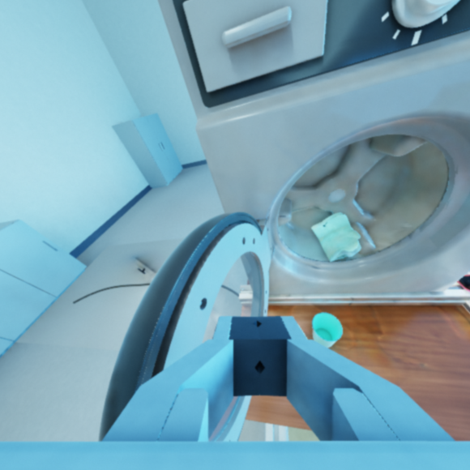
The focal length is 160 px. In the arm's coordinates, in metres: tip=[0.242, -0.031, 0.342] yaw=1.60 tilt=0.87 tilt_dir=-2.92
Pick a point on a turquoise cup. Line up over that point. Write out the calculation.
Turquoise cup: at (328, 323)
Where the gripper would land: (286, 394)
Offset right in the picture ~ 0.104 m
Offset up in the picture ~ 0.101 m
Picture right, in the arm's axes = (cos(yaw), sin(yaw)) = (cos(1.60), sin(1.60)) = (-0.029, 1.000)
Picture up, in the arm's axes = (-sin(yaw), cos(yaw)) = (-1.000, -0.029)
Move = offset right * picture right + offset up * picture up = 0.104 * (-0.029, 1.000) + 0.101 * (-1.000, -0.029) = (-0.104, 0.101) m
Target = tip + move = (0.242, -0.031) + (-0.104, 0.101) = (0.138, 0.070) m
Length of the move = sqrt((-0.104)**2 + 0.101**2) = 0.145 m
Lined up already (within 0.02 m)? 0.145 >= 0.02, so no
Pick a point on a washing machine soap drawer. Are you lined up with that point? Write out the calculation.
Washing machine soap drawer: at (221, 31)
Where the gripper would land: (286, 394)
Offset right in the picture ~ 0.002 m
Offset up in the picture ~ 0.181 m
Picture right, in the arm's axes = (cos(yaw), sin(yaw)) = (cos(1.60), sin(1.60)) = (-0.029, 1.000)
Picture up, in the arm's axes = (-sin(yaw), cos(yaw)) = (-1.000, -0.029)
Move = offset right * picture right + offset up * picture up = 0.002 * (-0.029, 1.000) + 0.181 * (-1.000, -0.029) = (-0.181, -0.003) m
Target = tip + move = (0.242, -0.031) + (-0.181, -0.003) = (0.061, -0.034) m
Length of the move = sqrt((-0.181)**2 + (-0.003)**2) = 0.181 m
Lined up (within 0.02 m)? 0.181 >= 0.02, so no
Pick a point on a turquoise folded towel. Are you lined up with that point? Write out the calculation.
Turquoise folded towel: at (329, 233)
Where the gripper would land: (286, 394)
Offset right in the picture ~ 0.151 m
Offset up in the picture ~ 0.257 m
Picture right, in the arm's axes = (cos(yaw), sin(yaw)) = (cos(1.60), sin(1.60)) = (-0.029, 1.000)
Picture up, in the arm's axes = (-sin(yaw), cos(yaw)) = (-1.000, -0.029)
Move = offset right * picture right + offset up * picture up = 0.151 * (-0.029, 1.000) + 0.257 * (-1.000, -0.029) = (-0.261, 0.144) m
Target = tip + move = (0.242, -0.031) + (-0.261, 0.144) = (-0.019, 0.113) m
Length of the move = sqrt((-0.261)**2 + 0.144**2) = 0.298 m
Lined up (within 0.02 m)? 0.298 >= 0.02, so no
